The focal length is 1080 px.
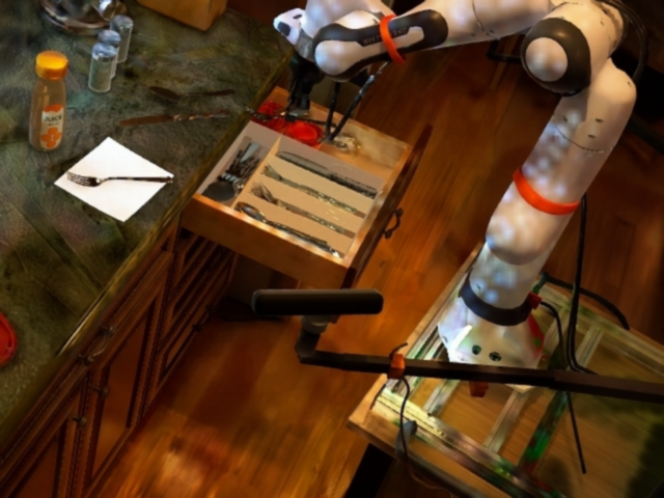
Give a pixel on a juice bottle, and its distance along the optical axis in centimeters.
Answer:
(45, 90), 184.4 centimeters

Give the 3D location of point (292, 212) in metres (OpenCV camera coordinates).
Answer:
(-0.081, -0.075, 2.192)

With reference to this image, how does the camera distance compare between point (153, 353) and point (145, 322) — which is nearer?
point (145, 322)

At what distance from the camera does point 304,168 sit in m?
2.297

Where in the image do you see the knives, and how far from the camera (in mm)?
(156, 117), 2074 mm

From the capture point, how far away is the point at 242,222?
6.824ft

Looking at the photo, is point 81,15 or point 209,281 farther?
point 209,281

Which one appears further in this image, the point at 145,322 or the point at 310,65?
the point at 145,322

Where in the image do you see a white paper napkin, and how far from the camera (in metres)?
(104, 165), 1.949 metres

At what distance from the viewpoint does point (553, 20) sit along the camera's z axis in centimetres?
158.6

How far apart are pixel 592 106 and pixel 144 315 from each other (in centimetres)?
96.9

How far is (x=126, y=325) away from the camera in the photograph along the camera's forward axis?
1996 mm

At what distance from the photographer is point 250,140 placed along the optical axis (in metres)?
2.332

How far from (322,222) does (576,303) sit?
542 millimetres

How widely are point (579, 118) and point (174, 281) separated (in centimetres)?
95.0

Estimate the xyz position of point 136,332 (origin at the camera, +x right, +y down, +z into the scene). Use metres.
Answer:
(-0.381, 0.163, 2.097)

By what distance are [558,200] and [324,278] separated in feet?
1.759

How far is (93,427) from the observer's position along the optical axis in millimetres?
2141

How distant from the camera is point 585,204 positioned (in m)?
1.881

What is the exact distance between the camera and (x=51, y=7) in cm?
220.6
